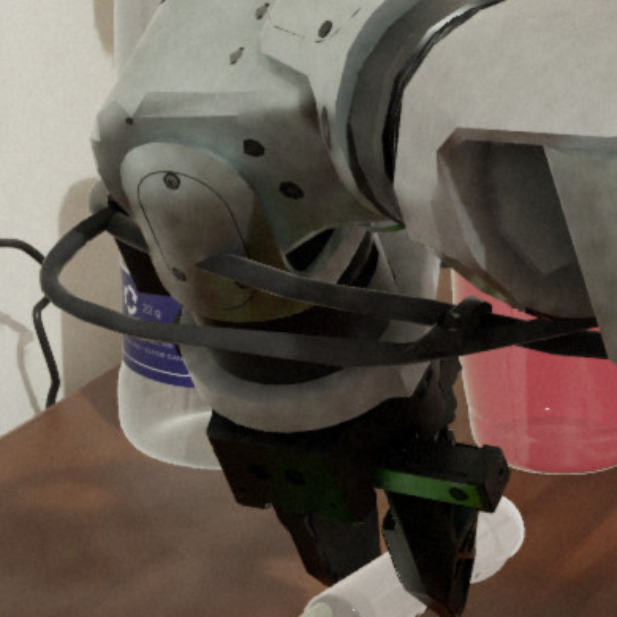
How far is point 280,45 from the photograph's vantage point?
0.861 metres

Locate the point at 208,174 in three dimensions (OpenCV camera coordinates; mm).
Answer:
(-23, -30, 886)

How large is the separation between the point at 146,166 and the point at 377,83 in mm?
88

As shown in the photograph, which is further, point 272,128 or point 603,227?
point 272,128

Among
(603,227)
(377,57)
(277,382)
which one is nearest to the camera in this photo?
(603,227)

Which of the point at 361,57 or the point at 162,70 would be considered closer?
the point at 361,57

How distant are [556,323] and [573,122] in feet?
0.338

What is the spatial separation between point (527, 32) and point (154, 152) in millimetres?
140

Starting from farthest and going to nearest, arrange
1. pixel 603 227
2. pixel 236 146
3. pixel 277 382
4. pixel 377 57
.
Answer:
pixel 277 382 → pixel 236 146 → pixel 377 57 → pixel 603 227

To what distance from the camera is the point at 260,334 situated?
0.878m

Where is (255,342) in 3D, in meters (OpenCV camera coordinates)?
(-0.012, 0.008, 0.878)

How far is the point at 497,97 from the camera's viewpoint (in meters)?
0.761

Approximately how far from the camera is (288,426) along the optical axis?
942 millimetres

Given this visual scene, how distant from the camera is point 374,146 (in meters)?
0.819

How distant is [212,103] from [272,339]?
2.15 inches

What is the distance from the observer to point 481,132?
0.760 metres

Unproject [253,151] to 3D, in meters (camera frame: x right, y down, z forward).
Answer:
(-0.012, -0.035, 0.880)

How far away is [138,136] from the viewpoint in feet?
2.931

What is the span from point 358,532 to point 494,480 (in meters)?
0.086

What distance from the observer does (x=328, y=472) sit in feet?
3.110

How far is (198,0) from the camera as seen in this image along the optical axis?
0.902m

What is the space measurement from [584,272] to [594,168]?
32 millimetres
